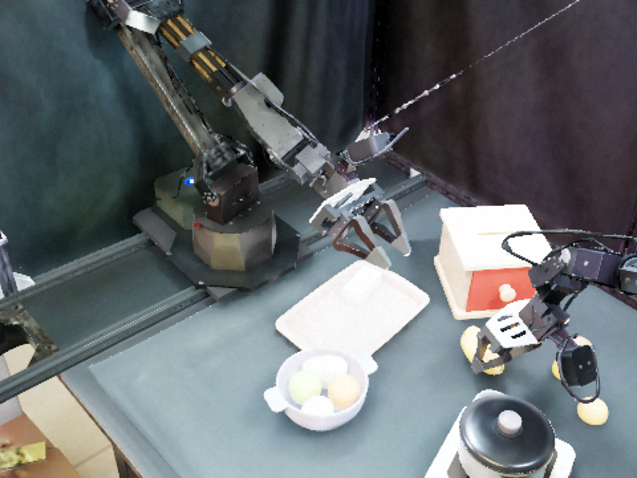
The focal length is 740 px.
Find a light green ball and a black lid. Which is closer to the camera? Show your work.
Light green ball: at (300, 383), depth ≈ 96.9 cm
Black lid: at (499, 446), depth ≈ 84.3 cm
Compare the depths: 84.3 < 96.9
Closer: black lid
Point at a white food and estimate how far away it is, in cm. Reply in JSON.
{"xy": [328, 369], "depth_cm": 98.6}
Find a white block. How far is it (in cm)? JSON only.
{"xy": [365, 279], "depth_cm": 117.8}
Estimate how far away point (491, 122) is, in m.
1.30
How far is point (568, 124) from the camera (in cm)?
119.1
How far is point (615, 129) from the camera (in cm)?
113.4
